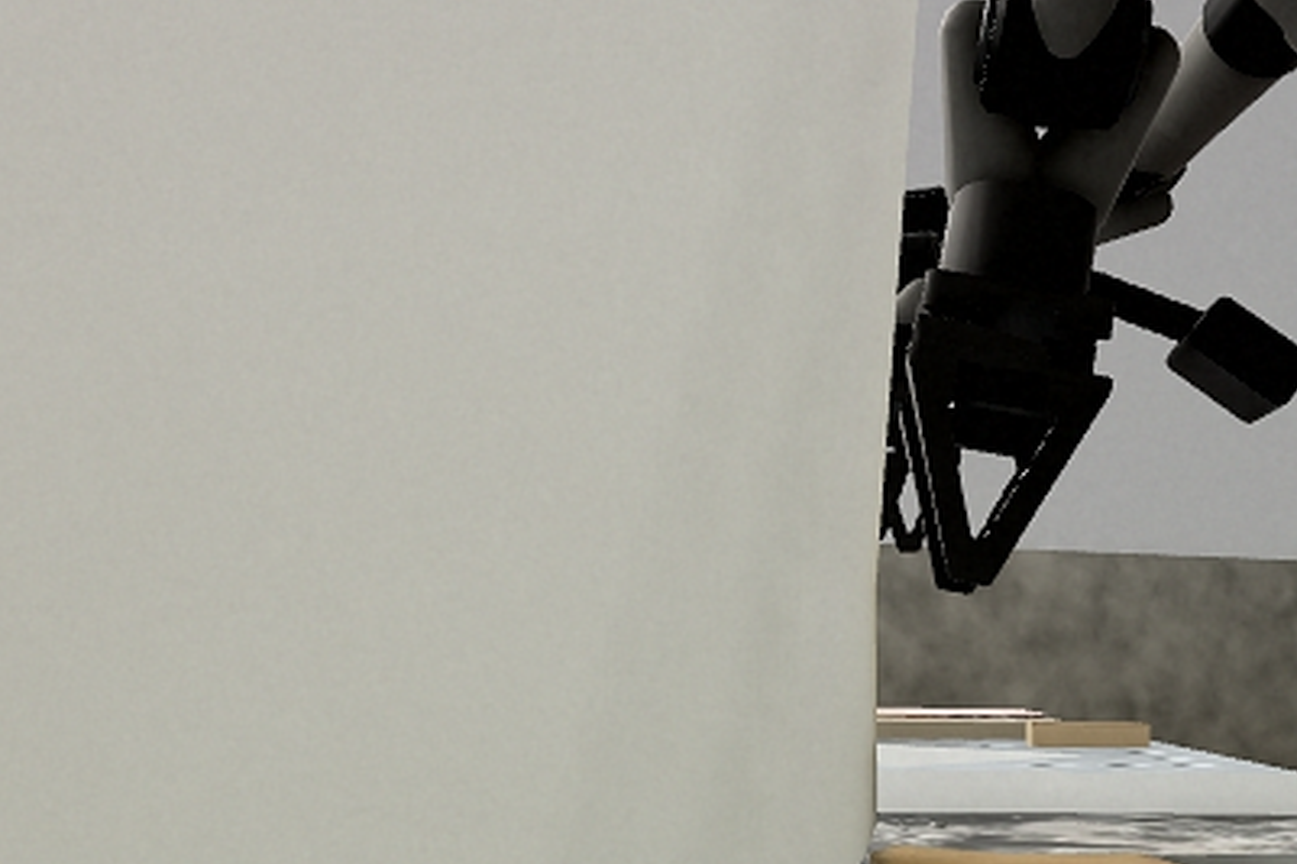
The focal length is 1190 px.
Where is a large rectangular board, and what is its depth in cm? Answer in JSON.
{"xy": [1140, 778], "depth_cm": 35.3}
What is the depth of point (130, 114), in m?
0.113
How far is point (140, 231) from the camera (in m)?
0.106
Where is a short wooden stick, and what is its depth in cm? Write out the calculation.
Pixel: (1033, 729)
Opposite edges: (1026, 734), (1148, 734)
Apparent span = 1148 - 1026 = 122 px
True span ~ 4.7 cm
Depth = focal length * true span / apparent span = 1190 * 4.7 / 122 = 45.8 cm
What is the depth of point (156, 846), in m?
0.079
